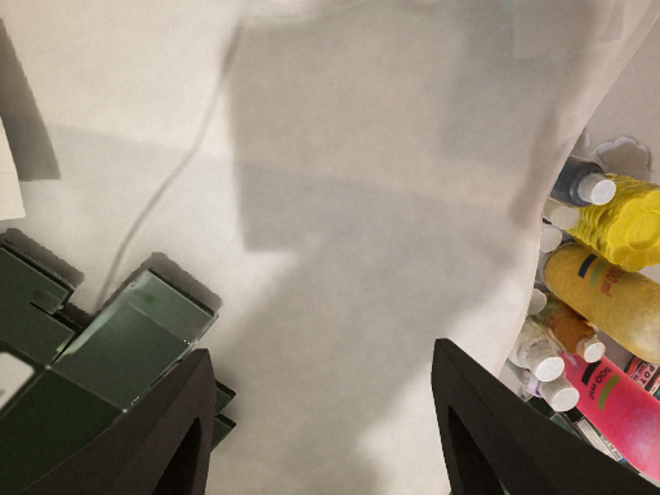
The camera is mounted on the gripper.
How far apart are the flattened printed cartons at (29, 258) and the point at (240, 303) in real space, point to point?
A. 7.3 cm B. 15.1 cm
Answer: A
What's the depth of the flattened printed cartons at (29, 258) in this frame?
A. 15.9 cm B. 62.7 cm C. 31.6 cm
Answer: A
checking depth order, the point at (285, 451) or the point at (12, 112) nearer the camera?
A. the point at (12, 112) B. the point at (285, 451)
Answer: A
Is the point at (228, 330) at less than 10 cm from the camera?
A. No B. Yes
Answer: A
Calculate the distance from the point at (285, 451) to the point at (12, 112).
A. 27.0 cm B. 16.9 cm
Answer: B
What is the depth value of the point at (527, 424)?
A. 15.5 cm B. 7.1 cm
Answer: B
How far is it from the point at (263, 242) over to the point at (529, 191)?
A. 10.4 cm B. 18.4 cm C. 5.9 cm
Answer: A
